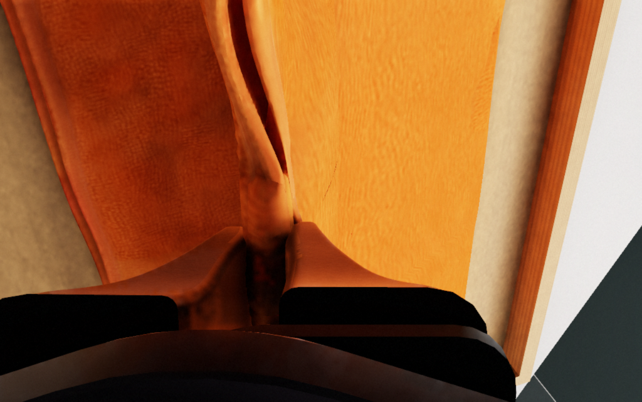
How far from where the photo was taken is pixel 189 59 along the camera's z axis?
0.224 metres

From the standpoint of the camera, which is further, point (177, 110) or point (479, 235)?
point (479, 235)

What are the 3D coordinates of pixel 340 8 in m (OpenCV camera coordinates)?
(0.006, -0.055, 0.207)

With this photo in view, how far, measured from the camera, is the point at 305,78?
0.151m

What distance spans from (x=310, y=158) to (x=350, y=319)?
78 millimetres

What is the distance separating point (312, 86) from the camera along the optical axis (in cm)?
15.4

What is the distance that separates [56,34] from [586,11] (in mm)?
188

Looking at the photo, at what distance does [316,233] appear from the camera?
0.134 m

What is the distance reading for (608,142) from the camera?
13.56 inches

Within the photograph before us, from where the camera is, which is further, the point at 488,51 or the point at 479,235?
the point at 479,235

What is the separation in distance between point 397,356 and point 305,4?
9.9cm

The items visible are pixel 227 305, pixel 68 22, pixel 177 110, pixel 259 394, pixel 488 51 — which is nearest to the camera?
pixel 259 394

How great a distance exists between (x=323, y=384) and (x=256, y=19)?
3.19 inches

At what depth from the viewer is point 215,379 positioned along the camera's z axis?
56mm

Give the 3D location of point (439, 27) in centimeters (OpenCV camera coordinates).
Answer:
(3.8, -5.6, 23.4)

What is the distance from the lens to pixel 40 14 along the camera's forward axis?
0.651 ft

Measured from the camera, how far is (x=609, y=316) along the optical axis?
116.9 cm
